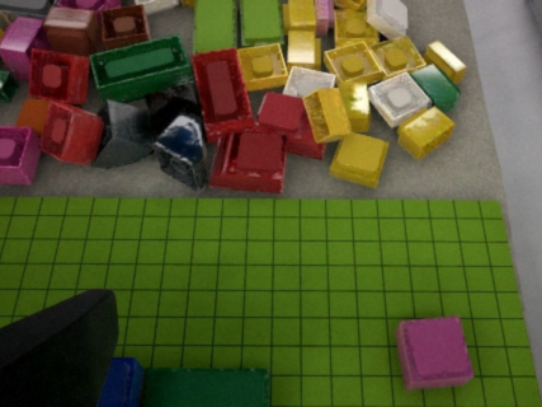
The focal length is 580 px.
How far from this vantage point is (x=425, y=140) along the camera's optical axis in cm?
37.8

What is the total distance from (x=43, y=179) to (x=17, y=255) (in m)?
0.058

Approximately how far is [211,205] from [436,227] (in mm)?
139

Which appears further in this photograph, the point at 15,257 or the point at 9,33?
the point at 9,33

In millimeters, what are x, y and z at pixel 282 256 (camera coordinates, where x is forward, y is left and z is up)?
(348, -7, -31)

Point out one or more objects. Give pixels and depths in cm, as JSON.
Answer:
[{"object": "red toy brick", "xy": [60, 74], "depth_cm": 39.5}, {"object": "magenta toy brick", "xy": [446, 355], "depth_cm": 29.2}, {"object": "green toy brick", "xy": [438, 94], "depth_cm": 39.7}]

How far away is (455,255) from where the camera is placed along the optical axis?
346 millimetres

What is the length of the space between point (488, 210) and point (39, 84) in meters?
0.311

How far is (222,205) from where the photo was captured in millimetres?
366

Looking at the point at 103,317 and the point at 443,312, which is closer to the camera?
the point at 103,317

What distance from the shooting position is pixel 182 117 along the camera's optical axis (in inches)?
14.59

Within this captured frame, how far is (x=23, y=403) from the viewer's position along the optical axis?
0.078 meters

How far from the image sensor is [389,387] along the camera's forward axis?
30.8 cm

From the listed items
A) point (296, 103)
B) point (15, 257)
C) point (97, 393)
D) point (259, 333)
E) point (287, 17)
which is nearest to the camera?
point (97, 393)

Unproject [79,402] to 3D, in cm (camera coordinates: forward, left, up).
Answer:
(9.3, 3.0, -3.1)

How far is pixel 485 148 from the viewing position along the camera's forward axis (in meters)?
0.394

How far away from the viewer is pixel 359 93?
0.399 meters

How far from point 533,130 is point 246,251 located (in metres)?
0.267
